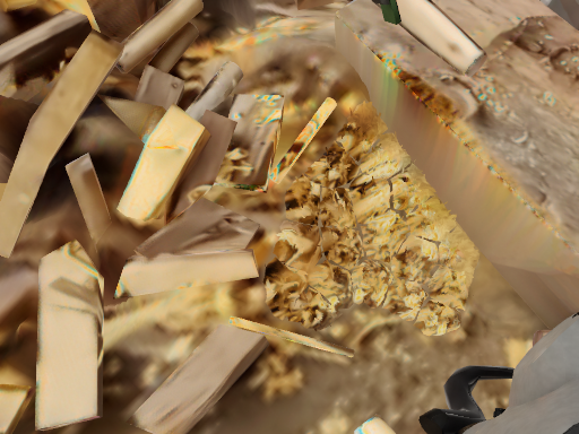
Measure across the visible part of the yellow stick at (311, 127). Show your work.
Real size: about 12.9 cm
Edges: (273, 180), (333, 99)
Size in pixels = sqrt((333 - 273)^2 + (180 - 99)^2) = 101 px
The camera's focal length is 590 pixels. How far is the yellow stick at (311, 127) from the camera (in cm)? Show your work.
Distance = focal length * real size / size in pixels = 590 * 12.9 / 101 = 75.4 cm
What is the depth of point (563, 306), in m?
0.665
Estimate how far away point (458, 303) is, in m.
0.722
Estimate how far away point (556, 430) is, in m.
0.252
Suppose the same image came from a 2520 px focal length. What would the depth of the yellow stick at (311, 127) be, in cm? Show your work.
Distance = focal length * real size / size in pixels = 2520 * 12.9 / 101 = 321.9 cm
